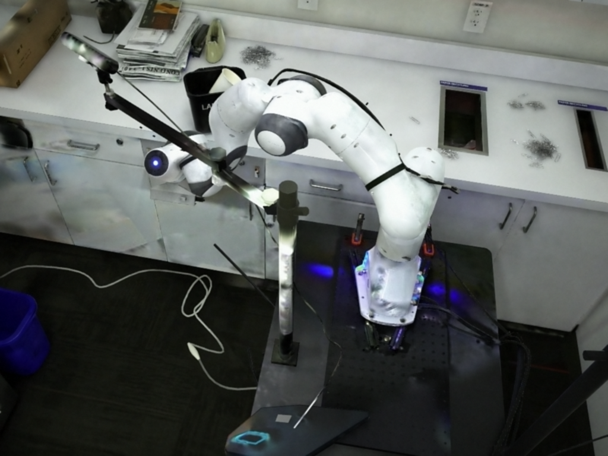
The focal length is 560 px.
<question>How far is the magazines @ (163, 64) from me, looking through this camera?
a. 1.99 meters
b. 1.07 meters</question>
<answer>a</answer>
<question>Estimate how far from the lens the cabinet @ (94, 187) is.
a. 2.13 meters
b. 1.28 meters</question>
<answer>a</answer>
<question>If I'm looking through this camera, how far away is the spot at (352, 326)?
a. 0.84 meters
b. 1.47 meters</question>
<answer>b</answer>
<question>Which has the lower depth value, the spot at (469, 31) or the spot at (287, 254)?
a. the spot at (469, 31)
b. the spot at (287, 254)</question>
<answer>b</answer>
